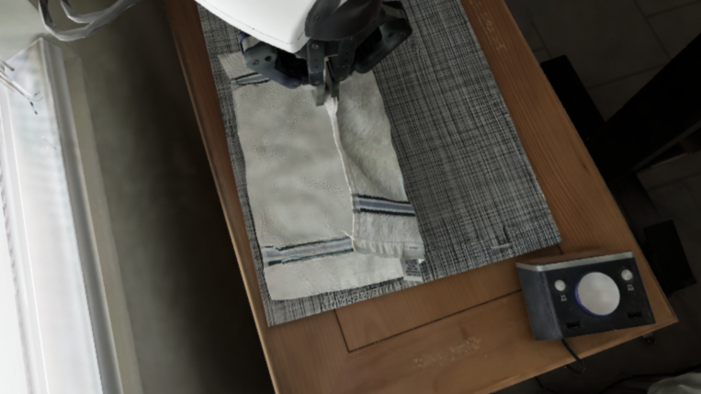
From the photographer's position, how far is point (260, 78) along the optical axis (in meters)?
0.604

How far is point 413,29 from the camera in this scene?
0.629 meters

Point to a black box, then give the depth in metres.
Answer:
(587, 291), 0.461 metres

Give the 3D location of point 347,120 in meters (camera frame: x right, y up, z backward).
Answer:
(-0.003, 0.072, -0.468)

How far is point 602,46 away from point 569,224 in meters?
1.007

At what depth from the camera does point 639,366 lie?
3.587 feet

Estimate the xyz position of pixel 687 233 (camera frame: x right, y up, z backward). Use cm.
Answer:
(80.5, -8.8, -118.4)

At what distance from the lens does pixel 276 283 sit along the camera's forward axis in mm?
522

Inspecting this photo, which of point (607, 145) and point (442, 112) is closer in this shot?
point (442, 112)

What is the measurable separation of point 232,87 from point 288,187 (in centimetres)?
14.8

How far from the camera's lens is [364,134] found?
476 millimetres

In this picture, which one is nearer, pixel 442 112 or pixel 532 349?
pixel 532 349

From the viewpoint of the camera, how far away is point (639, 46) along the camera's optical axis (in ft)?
4.407

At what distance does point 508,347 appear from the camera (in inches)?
20.14

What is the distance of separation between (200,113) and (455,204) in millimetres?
319

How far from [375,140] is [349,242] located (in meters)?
0.120

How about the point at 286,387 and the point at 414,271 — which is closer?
the point at 414,271

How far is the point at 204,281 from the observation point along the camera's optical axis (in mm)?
701
